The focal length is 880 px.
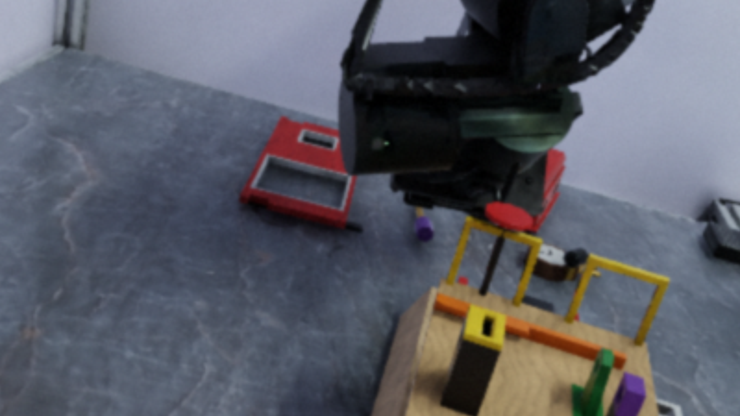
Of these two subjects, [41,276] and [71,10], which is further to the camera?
[71,10]

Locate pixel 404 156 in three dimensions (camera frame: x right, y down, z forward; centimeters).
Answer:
(1.8, -2.9, 48.5)

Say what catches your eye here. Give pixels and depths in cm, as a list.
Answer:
- wall [315, 161]: 77.5 cm
- green forked bar [596, 378]: 40.0 cm
- small black box [735, 252]: 81.6 cm

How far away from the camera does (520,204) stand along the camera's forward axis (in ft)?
1.948

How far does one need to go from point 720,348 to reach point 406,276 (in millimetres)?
238

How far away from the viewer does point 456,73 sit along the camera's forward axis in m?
0.470

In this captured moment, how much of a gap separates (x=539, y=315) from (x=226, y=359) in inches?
7.09

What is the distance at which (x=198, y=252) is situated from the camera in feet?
2.009

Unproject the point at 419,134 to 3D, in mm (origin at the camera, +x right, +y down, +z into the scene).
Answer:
(26, -41, 480)

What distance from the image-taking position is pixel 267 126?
85.0 centimetres

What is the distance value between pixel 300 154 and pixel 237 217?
0.129m

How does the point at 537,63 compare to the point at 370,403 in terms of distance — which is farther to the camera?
the point at 370,403

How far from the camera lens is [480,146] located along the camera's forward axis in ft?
1.671

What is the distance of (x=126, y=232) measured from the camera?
61.3 cm

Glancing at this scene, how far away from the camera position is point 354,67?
0.471 meters

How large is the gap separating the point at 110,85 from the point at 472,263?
0.402m

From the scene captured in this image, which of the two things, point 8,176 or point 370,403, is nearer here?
point 370,403

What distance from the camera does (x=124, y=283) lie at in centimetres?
55.7
